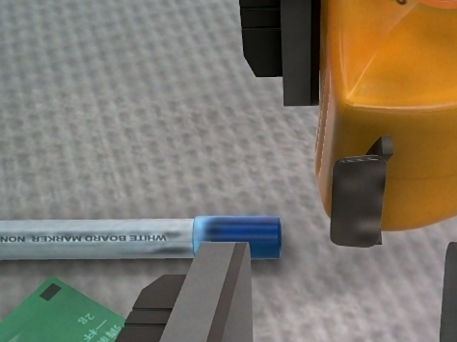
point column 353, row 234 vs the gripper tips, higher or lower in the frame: Higher
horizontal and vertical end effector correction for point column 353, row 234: 0.1 cm right, 1.0 cm up
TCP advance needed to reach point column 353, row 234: 0.9 cm
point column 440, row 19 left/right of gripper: Right
